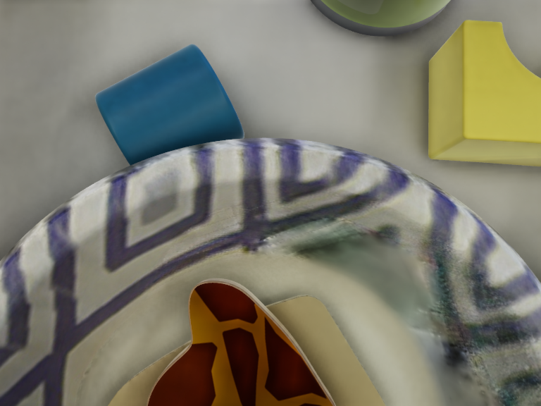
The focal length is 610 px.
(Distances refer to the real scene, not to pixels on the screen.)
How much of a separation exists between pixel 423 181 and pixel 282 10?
0.237ft

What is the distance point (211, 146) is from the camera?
138mm

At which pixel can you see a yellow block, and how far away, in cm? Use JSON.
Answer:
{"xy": [489, 106], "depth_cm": 14.8}

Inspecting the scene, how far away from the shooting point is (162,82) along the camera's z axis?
0.148 m

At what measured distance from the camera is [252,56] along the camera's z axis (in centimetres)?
17.8

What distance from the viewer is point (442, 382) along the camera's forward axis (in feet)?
0.535

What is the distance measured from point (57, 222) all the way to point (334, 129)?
82 mm

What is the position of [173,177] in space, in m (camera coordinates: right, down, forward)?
(-0.021, -0.006, 0.135)

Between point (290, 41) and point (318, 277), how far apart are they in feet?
0.225

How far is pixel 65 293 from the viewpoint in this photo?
14.2 cm

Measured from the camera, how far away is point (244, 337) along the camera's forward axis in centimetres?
14.8

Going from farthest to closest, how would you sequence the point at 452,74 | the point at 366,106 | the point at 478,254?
the point at 366,106 > the point at 452,74 > the point at 478,254

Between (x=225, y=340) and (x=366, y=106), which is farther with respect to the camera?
(x=366, y=106)

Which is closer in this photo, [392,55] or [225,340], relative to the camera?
[225,340]

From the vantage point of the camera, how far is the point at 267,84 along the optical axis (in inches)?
6.98

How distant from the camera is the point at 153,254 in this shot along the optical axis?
0.152 meters

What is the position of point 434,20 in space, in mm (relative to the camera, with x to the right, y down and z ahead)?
(48, -54, 181)

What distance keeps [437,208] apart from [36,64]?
11.9cm
